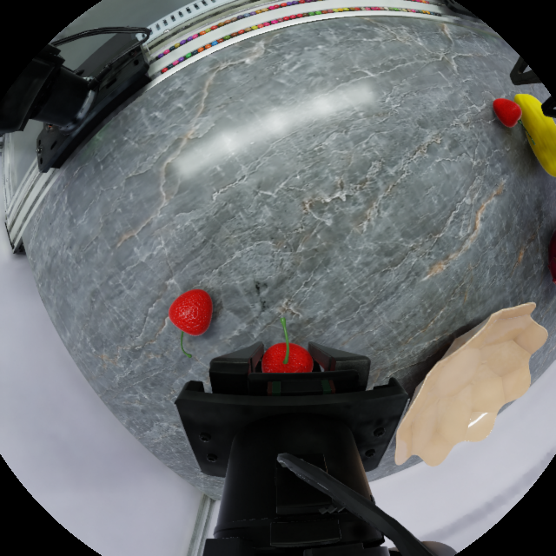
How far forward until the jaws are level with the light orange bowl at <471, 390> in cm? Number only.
1.5
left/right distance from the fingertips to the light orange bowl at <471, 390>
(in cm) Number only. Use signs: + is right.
+27.8
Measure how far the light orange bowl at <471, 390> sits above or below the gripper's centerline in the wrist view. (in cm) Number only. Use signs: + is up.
-11.0
